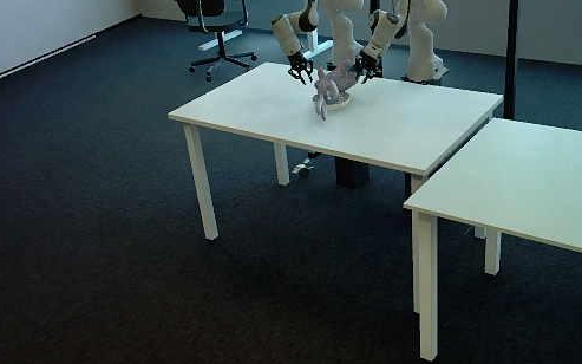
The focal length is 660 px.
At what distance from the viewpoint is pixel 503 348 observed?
268.8cm

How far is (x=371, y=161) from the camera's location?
264.0 cm

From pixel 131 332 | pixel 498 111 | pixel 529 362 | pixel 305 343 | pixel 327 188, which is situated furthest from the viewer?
pixel 498 111

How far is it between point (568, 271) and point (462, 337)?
0.687 metres

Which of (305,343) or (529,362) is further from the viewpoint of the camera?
(305,343)

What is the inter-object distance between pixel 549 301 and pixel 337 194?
1.400m

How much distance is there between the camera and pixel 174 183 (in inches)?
167.10

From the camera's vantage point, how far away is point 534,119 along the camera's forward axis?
4495mm

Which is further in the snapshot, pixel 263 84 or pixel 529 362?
pixel 263 84

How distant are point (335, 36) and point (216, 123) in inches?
34.96

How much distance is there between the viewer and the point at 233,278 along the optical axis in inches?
129.70

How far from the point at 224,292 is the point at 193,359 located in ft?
1.487

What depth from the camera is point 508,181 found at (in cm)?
236.7

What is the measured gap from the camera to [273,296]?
3.138m

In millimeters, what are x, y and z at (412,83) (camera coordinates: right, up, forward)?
(607, 492, 3295)

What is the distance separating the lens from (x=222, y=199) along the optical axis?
4.003 meters

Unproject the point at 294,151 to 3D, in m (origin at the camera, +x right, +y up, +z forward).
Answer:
(0.024, 0.203, 4.461)
